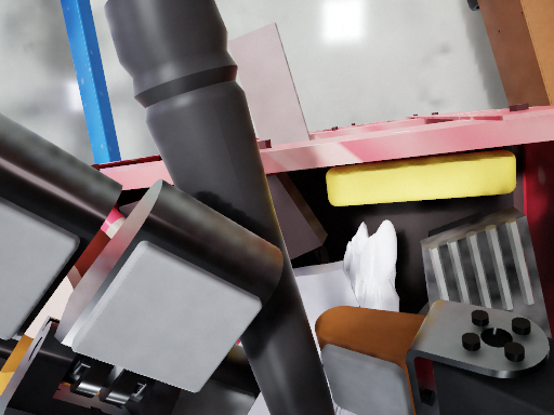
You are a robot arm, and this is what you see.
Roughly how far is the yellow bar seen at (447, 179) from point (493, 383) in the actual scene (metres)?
0.088
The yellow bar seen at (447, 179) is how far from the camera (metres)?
0.154
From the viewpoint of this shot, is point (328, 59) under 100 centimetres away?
Yes.
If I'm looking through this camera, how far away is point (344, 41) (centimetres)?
78.7
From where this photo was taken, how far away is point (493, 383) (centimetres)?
8.4
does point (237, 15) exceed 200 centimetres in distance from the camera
No.
